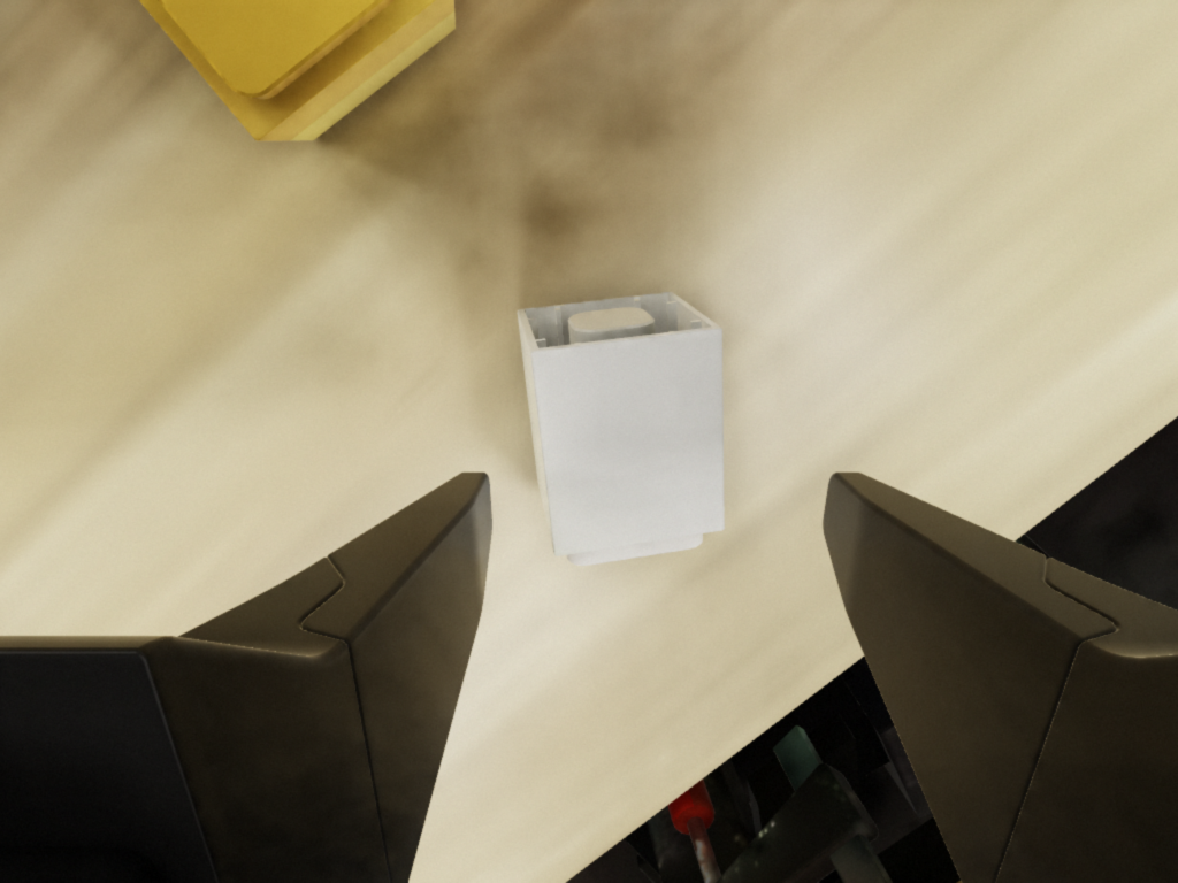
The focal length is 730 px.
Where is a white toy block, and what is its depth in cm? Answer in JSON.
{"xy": [607, 425], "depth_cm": 12.3}
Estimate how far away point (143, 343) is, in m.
0.14
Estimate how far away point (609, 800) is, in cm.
20.1
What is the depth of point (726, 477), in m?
0.17
